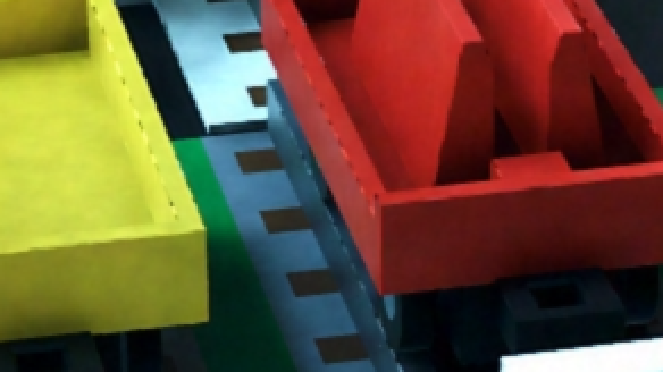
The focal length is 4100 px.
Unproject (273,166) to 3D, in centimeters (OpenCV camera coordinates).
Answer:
(-1.1, -0.4, 76.9)

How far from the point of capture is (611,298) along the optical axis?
656 millimetres

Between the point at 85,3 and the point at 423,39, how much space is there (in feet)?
0.238

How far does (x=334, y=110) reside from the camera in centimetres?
69.0

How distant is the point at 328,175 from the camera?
692 mm

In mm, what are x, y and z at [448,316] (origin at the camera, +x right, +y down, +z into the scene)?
(19, 22, 677)

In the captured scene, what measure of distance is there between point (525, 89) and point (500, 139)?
0.049 ft

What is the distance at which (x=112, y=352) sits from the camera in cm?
65.4

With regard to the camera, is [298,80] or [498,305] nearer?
[498,305]

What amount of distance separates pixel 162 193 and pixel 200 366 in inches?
2.08

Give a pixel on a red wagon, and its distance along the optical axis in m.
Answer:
[493,189], 0.656 m

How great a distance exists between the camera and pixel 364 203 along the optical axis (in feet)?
2.177

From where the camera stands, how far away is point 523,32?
2.238 ft

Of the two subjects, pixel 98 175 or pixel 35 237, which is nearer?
pixel 35 237

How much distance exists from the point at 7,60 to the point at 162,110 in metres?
0.069

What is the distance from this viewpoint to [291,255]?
73.8 centimetres

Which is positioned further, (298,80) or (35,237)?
(298,80)

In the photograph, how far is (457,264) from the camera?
66.0 centimetres

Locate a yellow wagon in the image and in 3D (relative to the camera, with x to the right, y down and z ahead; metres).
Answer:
[26, 139], at (-0.052, -0.008, 0.699)
